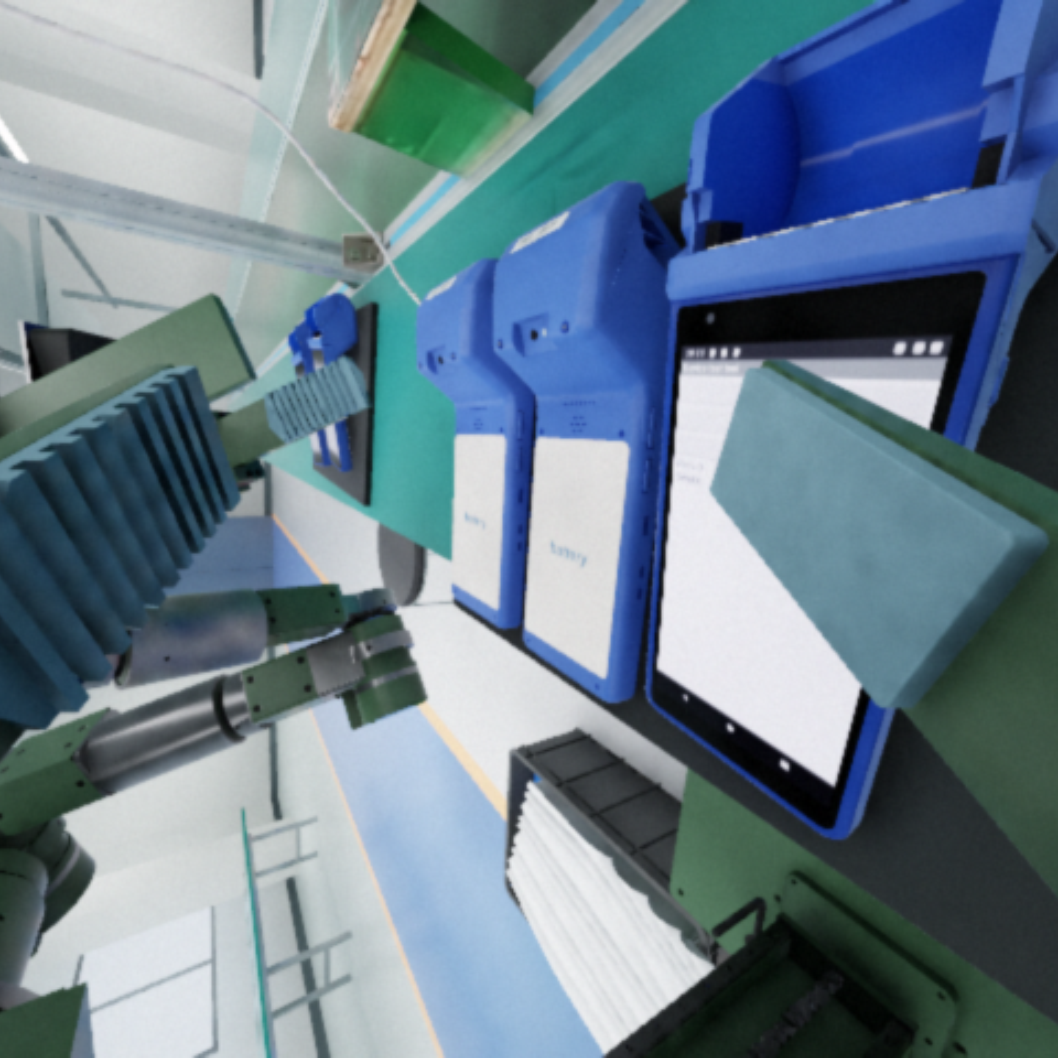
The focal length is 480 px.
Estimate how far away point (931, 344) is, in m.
0.104
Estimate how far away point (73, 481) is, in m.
0.051
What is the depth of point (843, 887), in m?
0.594
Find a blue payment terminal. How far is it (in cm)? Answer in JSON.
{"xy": [609, 247], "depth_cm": 18.0}
